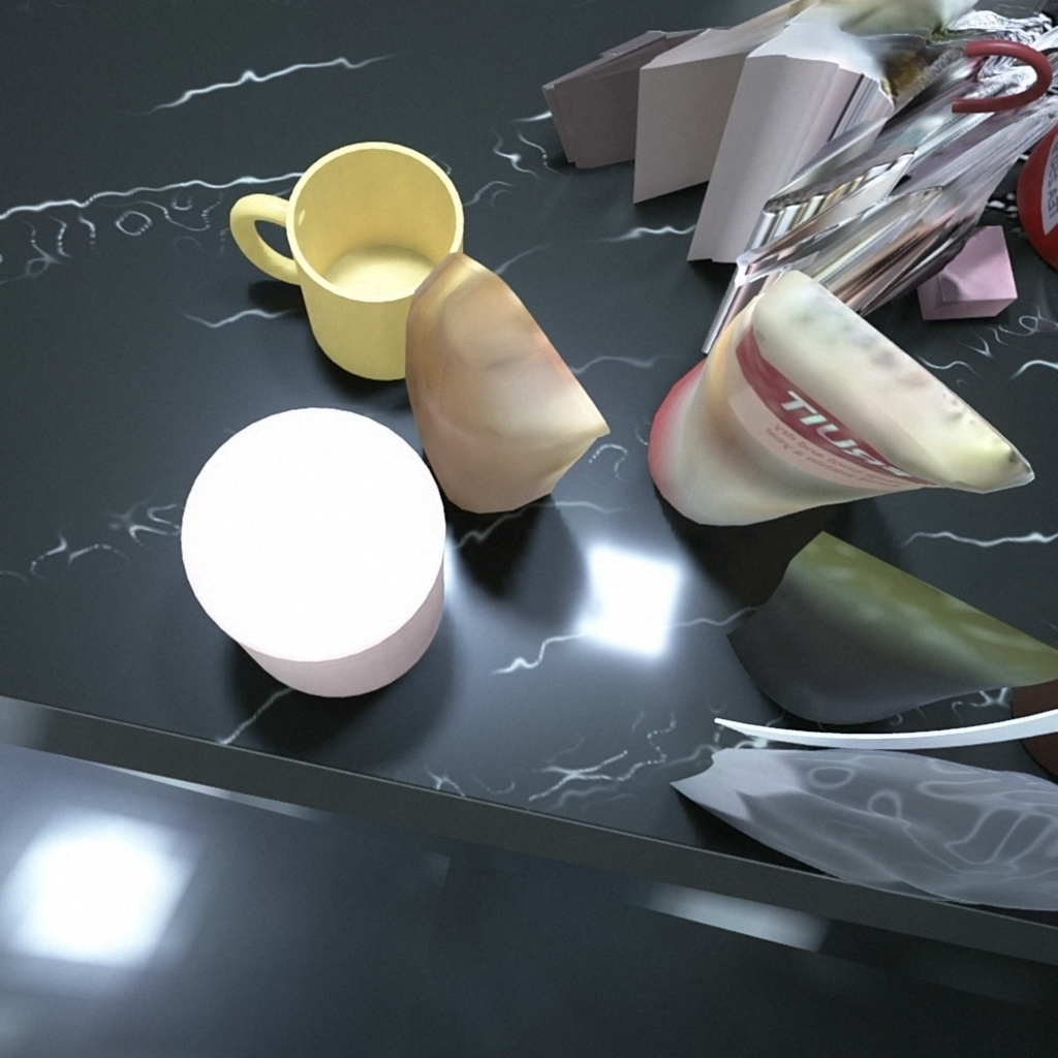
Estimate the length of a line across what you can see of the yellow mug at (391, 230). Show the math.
Actual size ≈ 9.5 cm
Endpoints: (304, 302), (451, 182)
Size in pixels = √((451 − 304)² + (302 − 182)²) = 190 px
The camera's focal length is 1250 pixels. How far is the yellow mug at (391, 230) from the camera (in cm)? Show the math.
Depth = focal length × actual size ÷ size in pixels = 1250 × 9.5 ÷ 190 = 62.5 cm
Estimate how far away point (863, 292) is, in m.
0.63
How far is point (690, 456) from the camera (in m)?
0.59
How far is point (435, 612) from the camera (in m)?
0.60
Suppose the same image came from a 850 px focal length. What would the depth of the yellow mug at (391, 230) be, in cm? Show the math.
Depth = focal length × actual size ÷ size in pixels = 850 × 9.5 ÷ 190 = 42.5 cm
